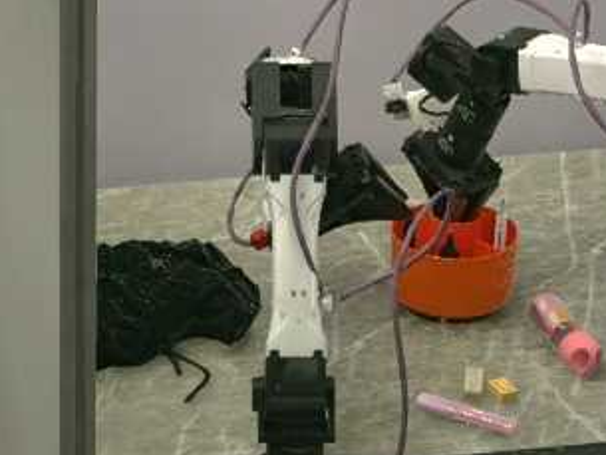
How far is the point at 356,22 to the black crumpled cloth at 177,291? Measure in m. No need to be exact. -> 0.5 metres.
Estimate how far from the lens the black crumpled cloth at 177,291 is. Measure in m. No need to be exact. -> 4.0 metres.
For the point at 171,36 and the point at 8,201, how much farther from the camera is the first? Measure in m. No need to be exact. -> 0.7 metres.
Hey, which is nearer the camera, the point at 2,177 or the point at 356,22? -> The point at 2,177.
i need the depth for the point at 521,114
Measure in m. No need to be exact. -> 4.4 metres.
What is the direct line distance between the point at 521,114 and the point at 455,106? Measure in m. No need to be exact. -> 0.5 metres.
